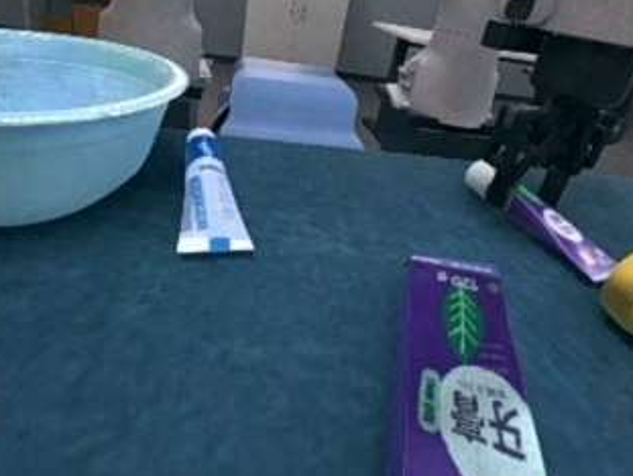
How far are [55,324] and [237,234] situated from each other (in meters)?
0.122

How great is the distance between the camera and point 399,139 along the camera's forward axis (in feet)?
2.339

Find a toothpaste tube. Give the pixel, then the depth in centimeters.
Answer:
(593, 255), 37.9 centimeters

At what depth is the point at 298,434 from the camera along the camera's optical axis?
21.5 centimetres

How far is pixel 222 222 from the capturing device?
0.310m

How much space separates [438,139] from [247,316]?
51.0cm

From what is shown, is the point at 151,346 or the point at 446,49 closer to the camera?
the point at 151,346

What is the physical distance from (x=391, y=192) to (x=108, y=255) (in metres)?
0.277

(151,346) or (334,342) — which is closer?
(151,346)

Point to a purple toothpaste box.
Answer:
(458, 344)

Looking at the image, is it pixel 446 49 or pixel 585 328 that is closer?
pixel 585 328

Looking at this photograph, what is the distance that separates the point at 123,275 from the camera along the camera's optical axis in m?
0.267

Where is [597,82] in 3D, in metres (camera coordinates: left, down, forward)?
(-0.226, -0.130, 0.317)

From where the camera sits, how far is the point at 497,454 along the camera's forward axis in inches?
7.36

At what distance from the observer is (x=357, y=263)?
326mm

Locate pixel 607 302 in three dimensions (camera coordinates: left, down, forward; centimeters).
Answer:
(-20.5, 3.6, 31.8)

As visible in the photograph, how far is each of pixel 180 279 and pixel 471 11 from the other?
56.8 cm

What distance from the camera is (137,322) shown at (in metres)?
0.243

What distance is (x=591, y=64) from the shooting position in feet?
1.021
